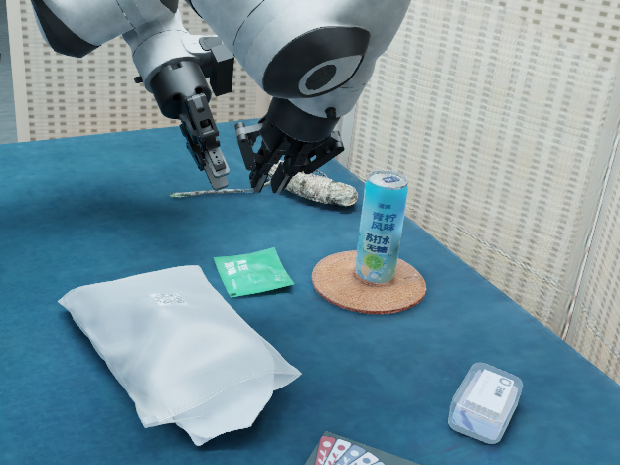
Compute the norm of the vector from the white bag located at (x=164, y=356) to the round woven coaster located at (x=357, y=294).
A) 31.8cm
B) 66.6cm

A)

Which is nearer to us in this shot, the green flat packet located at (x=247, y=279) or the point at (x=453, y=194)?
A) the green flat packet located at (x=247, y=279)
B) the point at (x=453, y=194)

A)

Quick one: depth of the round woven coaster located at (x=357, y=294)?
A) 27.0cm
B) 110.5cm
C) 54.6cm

B)

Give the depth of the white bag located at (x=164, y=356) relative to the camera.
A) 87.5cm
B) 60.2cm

A)

